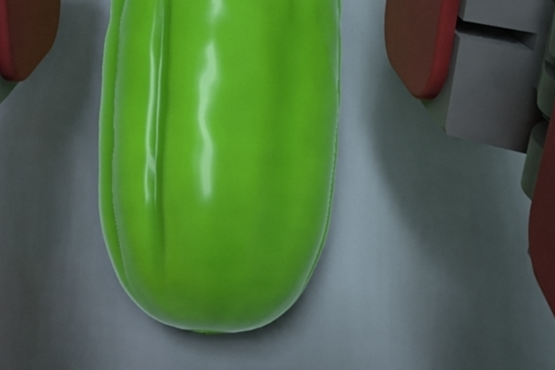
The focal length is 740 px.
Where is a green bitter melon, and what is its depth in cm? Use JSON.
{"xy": [177, 156], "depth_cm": 12.8}
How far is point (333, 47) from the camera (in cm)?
14.5
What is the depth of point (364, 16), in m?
0.188
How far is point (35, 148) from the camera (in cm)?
17.5
